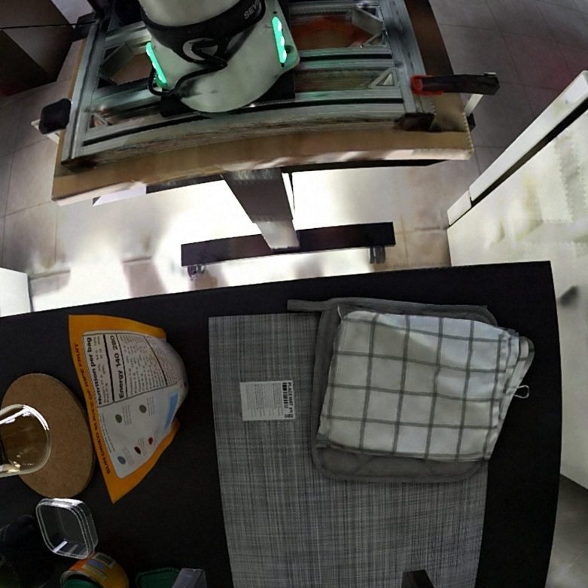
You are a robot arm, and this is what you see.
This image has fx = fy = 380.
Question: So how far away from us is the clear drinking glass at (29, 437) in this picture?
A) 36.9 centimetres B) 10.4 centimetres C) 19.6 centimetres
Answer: A)

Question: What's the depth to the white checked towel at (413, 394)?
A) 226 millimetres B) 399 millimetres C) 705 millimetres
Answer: B)

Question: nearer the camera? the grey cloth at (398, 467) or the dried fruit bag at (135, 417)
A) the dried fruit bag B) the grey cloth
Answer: A)

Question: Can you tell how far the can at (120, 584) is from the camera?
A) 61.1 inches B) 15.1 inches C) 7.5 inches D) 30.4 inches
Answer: B)

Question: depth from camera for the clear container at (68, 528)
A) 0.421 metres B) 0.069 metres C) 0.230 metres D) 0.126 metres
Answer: A)

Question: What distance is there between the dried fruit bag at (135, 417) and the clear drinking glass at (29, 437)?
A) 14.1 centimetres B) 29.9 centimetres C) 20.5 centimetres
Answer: C)

